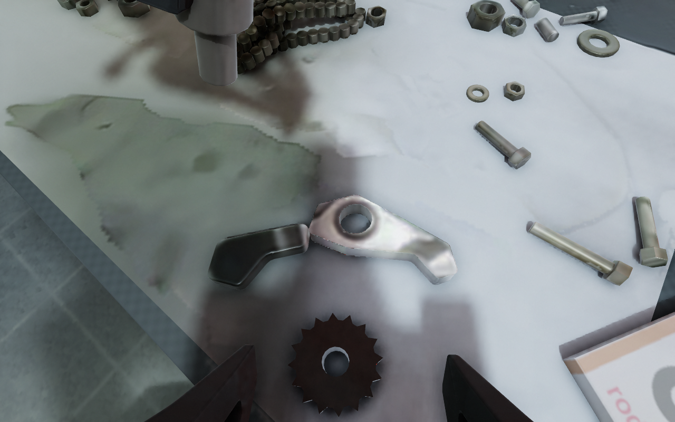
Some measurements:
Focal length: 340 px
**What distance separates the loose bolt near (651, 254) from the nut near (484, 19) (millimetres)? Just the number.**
154

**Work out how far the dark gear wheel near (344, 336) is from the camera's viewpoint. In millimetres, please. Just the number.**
119

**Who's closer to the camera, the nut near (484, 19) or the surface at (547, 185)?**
surface at (547, 185)

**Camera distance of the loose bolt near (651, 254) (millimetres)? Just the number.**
135

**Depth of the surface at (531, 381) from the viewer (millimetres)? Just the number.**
121

